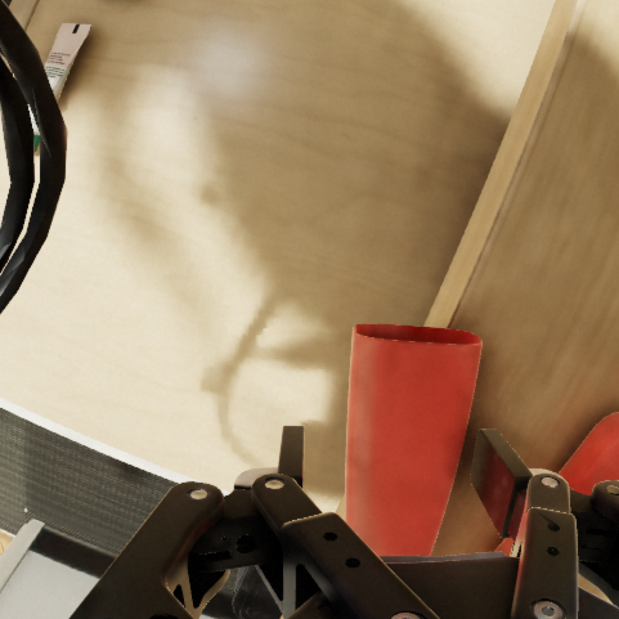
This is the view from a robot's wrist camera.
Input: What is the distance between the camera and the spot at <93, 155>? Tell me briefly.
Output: Approximately 22 cm.
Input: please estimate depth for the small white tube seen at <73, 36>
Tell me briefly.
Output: Around 20 cm.
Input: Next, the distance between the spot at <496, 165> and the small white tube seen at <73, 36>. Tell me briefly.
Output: ~21 cm
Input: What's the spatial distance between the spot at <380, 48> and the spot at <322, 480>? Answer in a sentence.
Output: I'd say 23 cm.
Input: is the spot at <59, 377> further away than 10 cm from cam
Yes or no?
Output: yes
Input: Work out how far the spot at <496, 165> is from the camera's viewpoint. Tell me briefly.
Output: 17 cm from the camera.
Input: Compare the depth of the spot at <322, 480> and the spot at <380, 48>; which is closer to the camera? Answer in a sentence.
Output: That's the spot at <380, 48>.
